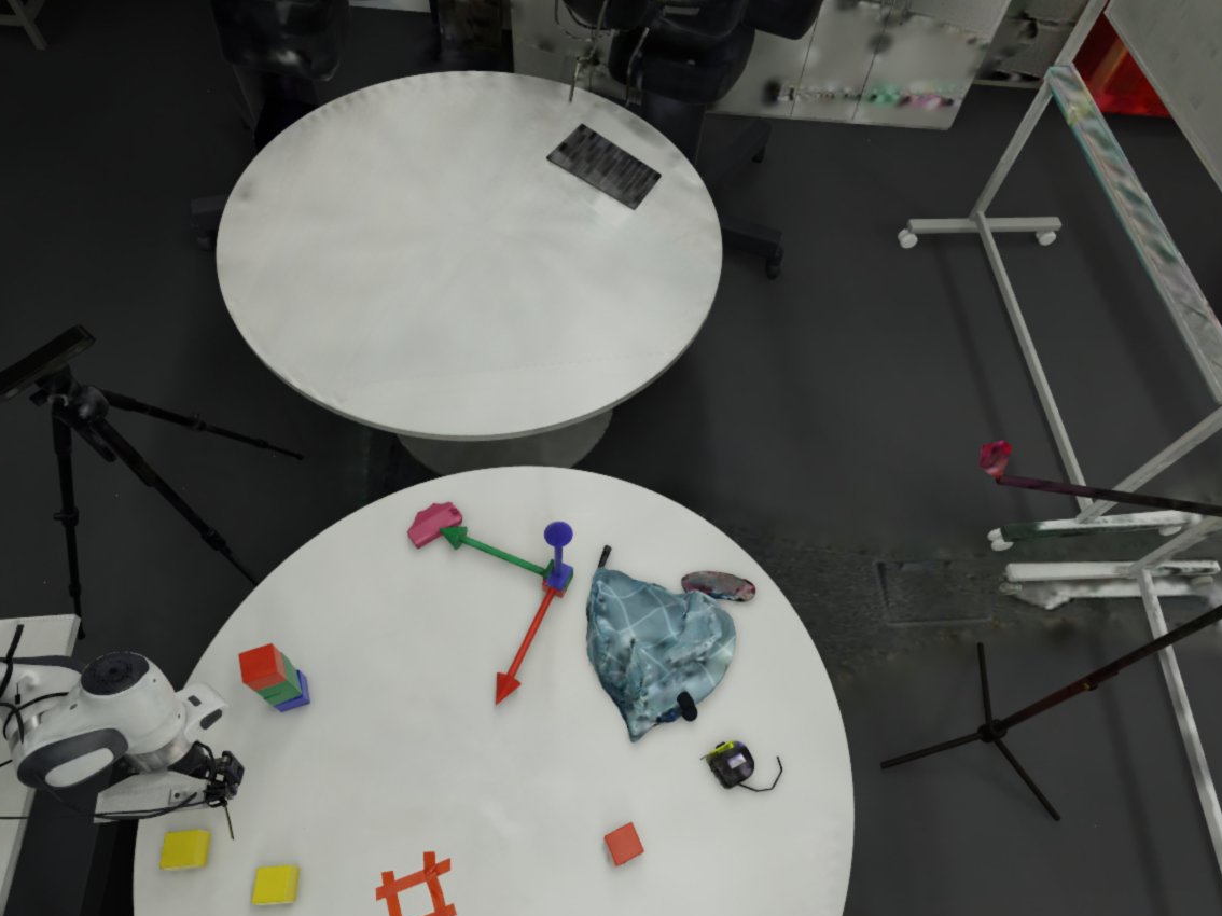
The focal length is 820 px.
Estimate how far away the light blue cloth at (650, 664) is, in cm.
152.4
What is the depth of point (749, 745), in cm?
148.9
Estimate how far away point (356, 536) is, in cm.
160.2
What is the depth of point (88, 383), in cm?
251.3
